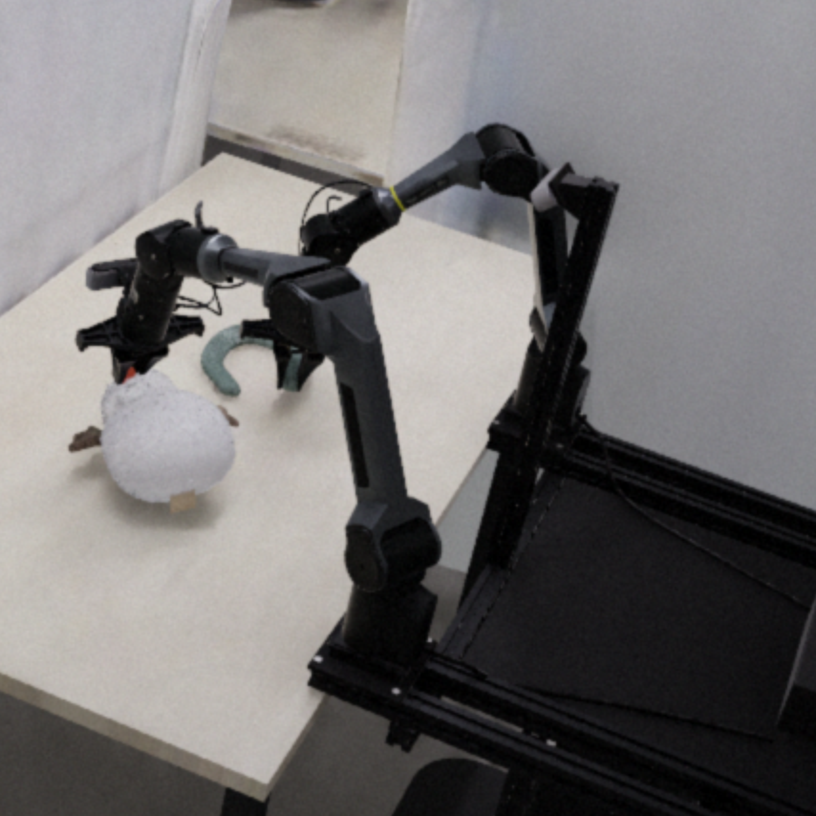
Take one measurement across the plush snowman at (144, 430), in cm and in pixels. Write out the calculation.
Physical span ≈ 18.8 cm
Opposite edges: (100, 403), (223, 480)
Span in the image = √((223 − 100)² + (480 − 403)²) = 145 px
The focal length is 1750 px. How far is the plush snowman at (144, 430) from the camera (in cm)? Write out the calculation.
Distance = focal length × physical span / span in the image = 1750 × 18.8 / 145 = 226.9 cm
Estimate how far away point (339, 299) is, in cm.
186.2
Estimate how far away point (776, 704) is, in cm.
208.0
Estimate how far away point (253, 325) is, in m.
2.35
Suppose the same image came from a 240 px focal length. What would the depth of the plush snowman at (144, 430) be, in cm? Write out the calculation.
Distance = focal length × physical span / span in the image = 240 × 18.8 / 145 = 31.1 cm
